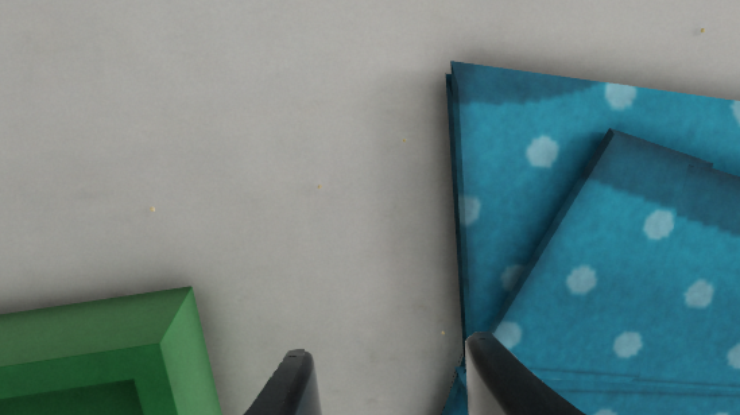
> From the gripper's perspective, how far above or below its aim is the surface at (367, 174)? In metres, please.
up by 0.022 m
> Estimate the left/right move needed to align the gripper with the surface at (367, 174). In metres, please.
left by 0.003 m
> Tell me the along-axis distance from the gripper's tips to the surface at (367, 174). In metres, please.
approximately 0.067 m
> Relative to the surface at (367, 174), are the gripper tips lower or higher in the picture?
lower
